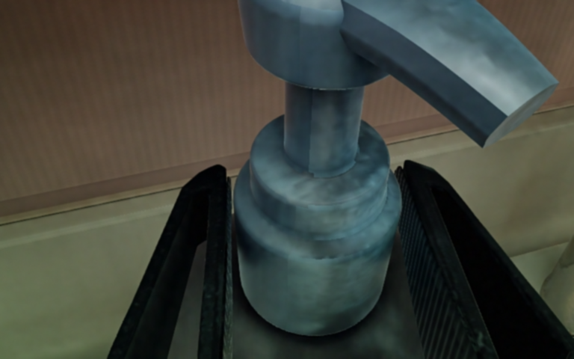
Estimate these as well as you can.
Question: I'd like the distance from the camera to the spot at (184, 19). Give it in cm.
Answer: It's roughly 19.0 cm from the lens.

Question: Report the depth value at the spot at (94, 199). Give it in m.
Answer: Roughly 0.229 m from the viewpoint.

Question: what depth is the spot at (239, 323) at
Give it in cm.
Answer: Approximately 12.1 cm.

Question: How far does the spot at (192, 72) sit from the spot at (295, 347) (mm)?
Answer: Approximately 117 mm.

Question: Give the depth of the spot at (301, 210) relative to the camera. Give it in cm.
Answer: Depth: 9.0 cm.

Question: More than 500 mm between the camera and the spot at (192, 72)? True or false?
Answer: false

